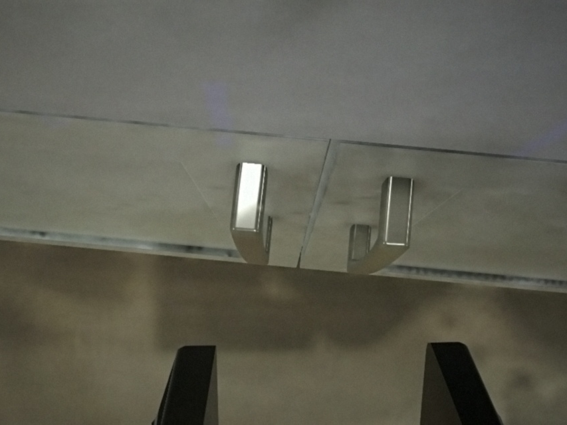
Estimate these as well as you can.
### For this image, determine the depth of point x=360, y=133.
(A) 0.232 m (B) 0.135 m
(A)

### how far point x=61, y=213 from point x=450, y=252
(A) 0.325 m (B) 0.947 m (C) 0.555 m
(A)

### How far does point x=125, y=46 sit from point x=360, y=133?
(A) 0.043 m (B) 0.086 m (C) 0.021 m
(B)

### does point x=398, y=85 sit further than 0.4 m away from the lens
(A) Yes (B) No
(B)

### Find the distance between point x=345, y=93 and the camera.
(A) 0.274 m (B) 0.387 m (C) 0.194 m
(C)

